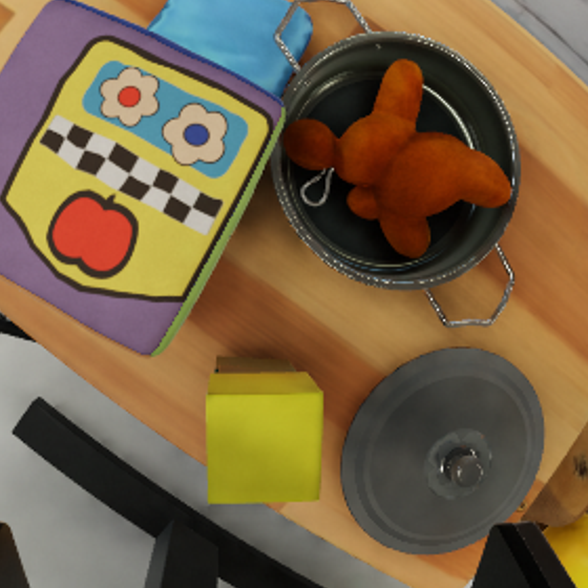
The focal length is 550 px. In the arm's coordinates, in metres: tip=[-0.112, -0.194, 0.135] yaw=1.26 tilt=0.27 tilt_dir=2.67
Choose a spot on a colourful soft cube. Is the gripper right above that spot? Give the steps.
Colourful soft cube: at (129, 145)
Going straight down, the gripper lands at: (242, 461)
Offset right in the image ≈ -0.029 m
Offset up in the image ≈ 0.080 m
Image right, in the arm's axes = (cos(yaw), sin(yaw)) = (cos(1.26), sin(1.26)) = (0.306, 0.952)
Image up, in the arm's axes = (-sin(yaw), cos(yaw)) = (-0.952, 0.306)
Move = offset right × image right + offset up × image up = -0.029 × (0.306, 0.952) + 0.080 × (-0.952, 0.306) = (-0.085, -0.003) m
Goal = tip + move = (-0.112, -0.194) + (-0.085, -0.003) = (-0.197, -0.197) m
Length of the move = √((-0.085)² + (-0.003)²) = 0.085 m
Lined up (within 0.02 m)? 0.085 ≥ 0.02, so no
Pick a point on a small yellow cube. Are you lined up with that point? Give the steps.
Small yellow cube: at (269, 429)
Going straight down, the gripper lands at: (242, 461)
Offset right in the image ≈ 0.007 m
Offset up in the image ≈ 0.008 m
Image right, in the arm's axes = (cos(yaw), sin(yaw)) = (cos(1.26), sin(1.26)) = (0.306, 0.952)
Image up, in the arm's axes = (-sin(yaw), cos(yaw)) = (-0.952, 0.306)
Move = offset right × image right + offset up × image up = 0.007 × (0.306, 0.952) + 0.008 × (-0.952, 0.306) = (-0.005, 0.009) m
Goal = tip + move = (-0.112, -0.194) + (-0.005, 0.009) = (-0.117, -0.185) m
Length of the move = √((-0.005)² + 0.009²) = 0.010 m
Lined up (within 0.02 m)? 0.010 < 0.02, so yes
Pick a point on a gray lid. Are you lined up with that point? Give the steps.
Gray lid: at (425, 479)
Going straight down, the gripper lands at: (242, 461)
Offset right in the image ≈ 0.077 m
Offset up in the image ≈ -0.040 m
Image right, in the arm's axes = (cos(yaw), sin(yaw)) = (cos(1.26), sin(1.26)) = (0.306, 0.952)
Image up, in the arm's axes = (-sin(yaw), cos(yaw)) = (-0.952, 0.306)
Move = offset right × image right + offset up × image up = 0.077 × (0.306, 0.952) + (-0.040) × (-0.952, 0.306) = (0.062, 0.061) m
Goal = tip + move = (-0.112, -0.194) + (0.062, 0.061) = (-0.050, -0.133) m
Length of the move = √(0.062² + 0.061²) = 0.087 m
Lined up (within 0.02 m)? 0.087 ≥ 0.02, so no
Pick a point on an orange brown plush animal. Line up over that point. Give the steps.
Orange brown plush animal: at (404, 171)
Going straight down, the gripper lands at: (242, 461)
Offset right in the image ≈ 0.060 m
Offset up in the image ≈ 0.083 m
Image right, in the arm's axes = (cos(yaw), sin(yaw)) = (cos(1.26), sin(1.26)) = (0.306, 0.952)
Image up, in the arm's axes = (-sin(yaw), cos(yaw)) = (-0.952, 0.306)
Move = offset right × image right + offset up × image up = 0.060 × (0.306, 0.952) + 0.083 × (-0.952, 0.306) = (-0.061, 0.083) m
Goal = tip + move = (-0.112, -0.194) + (-0.061, 0.083) = (-0.173, -0.111) m
Length of the move = √((-0.061)² + 0.083²) = 0.103 m
Lined up before the move (within 0.02 m)? 0.103 ≥ 0.02, so no
